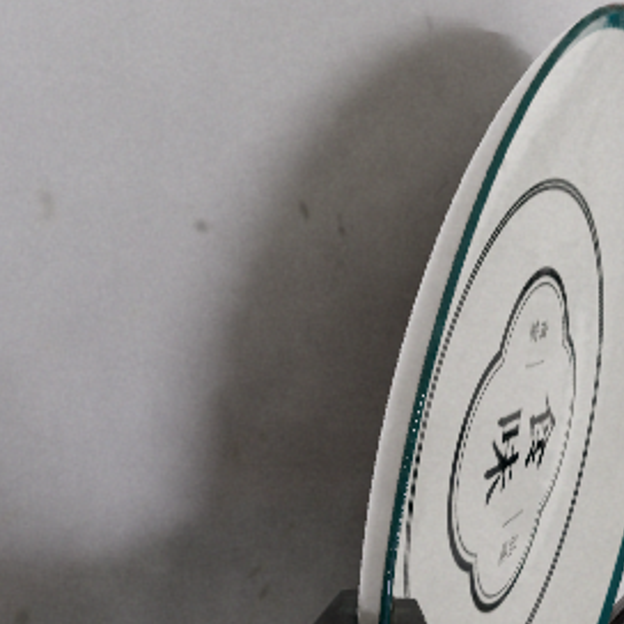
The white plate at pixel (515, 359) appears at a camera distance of 18.0 centimeters.
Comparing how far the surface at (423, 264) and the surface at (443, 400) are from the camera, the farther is the surface at (423, 264).
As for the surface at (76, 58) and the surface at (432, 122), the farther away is the surface at (432, 122).
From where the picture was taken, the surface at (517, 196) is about 16.5 centimeters away.
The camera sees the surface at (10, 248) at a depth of 11.8 centimeters.
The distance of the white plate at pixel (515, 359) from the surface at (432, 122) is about 5.5 centimeters.
